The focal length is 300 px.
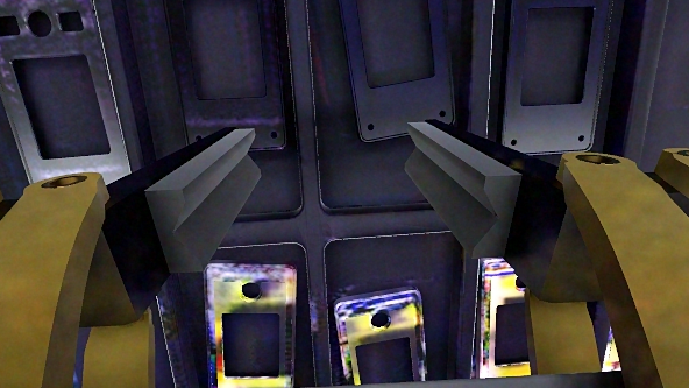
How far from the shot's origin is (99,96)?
14.6 centimetres

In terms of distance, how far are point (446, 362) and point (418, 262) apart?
0.252ft

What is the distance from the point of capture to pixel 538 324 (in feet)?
0.178

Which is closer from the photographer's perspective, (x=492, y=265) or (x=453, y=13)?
(x=453, y=13)

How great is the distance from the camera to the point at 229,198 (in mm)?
93

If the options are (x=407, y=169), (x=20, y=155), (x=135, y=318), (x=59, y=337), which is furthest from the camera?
(x=20, y=155)

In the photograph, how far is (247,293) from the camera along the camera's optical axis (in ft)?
0.588

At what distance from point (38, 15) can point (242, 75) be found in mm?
95

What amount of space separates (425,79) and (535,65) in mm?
63

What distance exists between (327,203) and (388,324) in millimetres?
84

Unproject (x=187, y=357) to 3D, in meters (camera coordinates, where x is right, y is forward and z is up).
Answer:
(-0.094, 0.177, -0.098)

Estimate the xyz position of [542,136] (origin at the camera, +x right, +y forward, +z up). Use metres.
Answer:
(0.108, 0.170, 0.031)

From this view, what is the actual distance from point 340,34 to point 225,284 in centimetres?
14.8

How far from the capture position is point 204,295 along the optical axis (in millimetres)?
177

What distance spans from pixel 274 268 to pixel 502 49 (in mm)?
170

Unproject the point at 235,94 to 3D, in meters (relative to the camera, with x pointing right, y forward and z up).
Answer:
(-0.056, 0.157, 0.050)

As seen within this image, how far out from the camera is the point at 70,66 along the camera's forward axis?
14.8 cm

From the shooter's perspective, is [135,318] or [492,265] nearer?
[135,318]

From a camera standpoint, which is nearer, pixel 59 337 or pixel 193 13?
pixel 59 337

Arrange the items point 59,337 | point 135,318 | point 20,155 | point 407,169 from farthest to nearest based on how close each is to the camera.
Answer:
point 20,155, point 407,169, point 135,318, point 59,337

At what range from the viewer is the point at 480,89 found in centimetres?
15.4

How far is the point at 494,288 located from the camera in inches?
7.31

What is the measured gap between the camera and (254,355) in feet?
0.617
